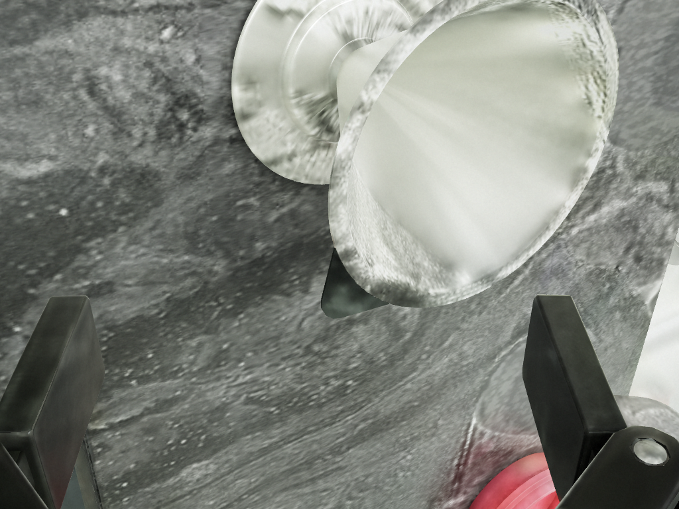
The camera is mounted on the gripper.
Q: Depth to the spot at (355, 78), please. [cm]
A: Maybe 25.3cm.
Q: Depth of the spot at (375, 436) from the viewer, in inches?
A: Somewhere near 17.2in.
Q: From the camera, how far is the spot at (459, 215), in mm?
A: About 286mm from the camera.
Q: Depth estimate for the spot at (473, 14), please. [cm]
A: I'd say 24.0cm.
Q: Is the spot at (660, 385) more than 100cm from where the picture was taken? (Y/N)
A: N.
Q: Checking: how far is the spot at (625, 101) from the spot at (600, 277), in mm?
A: The distance is about 115mm.
